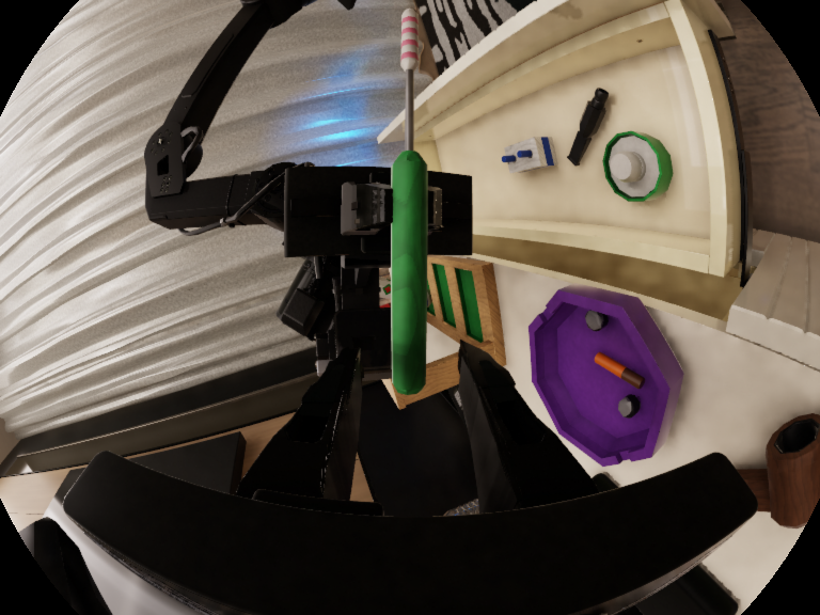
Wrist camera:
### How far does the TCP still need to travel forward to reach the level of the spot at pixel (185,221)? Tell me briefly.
0.177 meters or so.

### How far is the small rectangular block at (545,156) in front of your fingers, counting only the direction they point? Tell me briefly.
Around 0.262 meters forward.

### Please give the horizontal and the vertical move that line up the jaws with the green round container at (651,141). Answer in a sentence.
Jog 0.204 meters to the right and 0.113 meters up.

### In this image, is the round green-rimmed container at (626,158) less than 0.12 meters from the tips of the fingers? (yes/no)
No.

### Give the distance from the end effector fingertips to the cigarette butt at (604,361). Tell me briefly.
roughly 0.166 meters

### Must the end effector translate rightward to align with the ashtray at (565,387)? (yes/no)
Yes.

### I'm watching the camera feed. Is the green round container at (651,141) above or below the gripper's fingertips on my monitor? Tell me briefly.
In the picture, the green round container at (651,141) is above the gripper's fingertips.

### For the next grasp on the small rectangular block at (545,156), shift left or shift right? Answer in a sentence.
For the small rectangular block at (545,156), it's right.

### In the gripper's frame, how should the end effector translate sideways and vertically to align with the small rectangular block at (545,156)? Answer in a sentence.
To line the gripper up with the small rectangular block at (545,156) in its own frame, it should move 0.158 meters to the right and 0.093 meters up.

